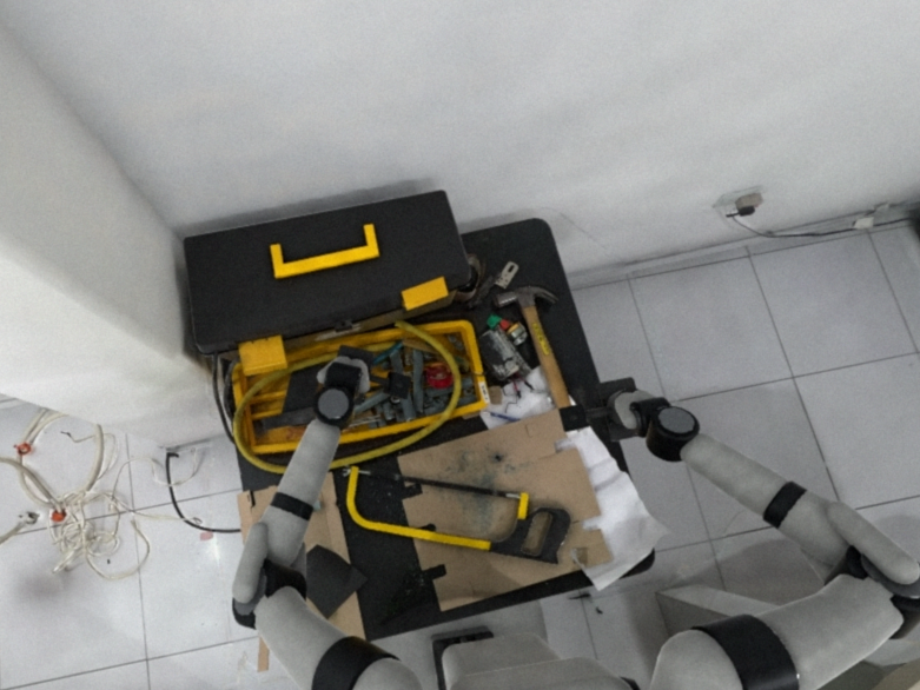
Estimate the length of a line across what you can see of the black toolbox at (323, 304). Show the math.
Actual size ≈ 49.7 cm
Edge pixels: (196, 345), (467, 259)
Size in the image = √((467 - 196)² + (345 - 259)²) = 284 px
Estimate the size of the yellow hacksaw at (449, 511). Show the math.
Actual size ≈ 43.2 cm
Edge pixels: (347, 493), (566, 533)
Size in the image = √((566 - 347)² + (533 - 493)²) = 223 px
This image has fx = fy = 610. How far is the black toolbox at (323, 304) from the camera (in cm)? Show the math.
Distance = focal length × actual size / size in the image = 610 × 49.7 / 284 = 106.8 cm
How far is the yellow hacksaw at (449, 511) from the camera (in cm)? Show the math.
Distance = focal length × actual size / size in the image = 610 × 43.2 / 223 = 118.2 cm
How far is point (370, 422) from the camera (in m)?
1.237
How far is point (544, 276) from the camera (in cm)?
133.6
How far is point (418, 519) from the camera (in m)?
1.208
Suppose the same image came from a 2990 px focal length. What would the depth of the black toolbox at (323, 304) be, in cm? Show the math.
Distance = focal length × actual size / size in the image = 2990 × 49.7 / 284 = 523.2 cm
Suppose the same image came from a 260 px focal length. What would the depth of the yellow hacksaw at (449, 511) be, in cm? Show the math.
Distance = focal length × actual size / size in the image = 260 × 43.2 / 223 = 50.4 cm
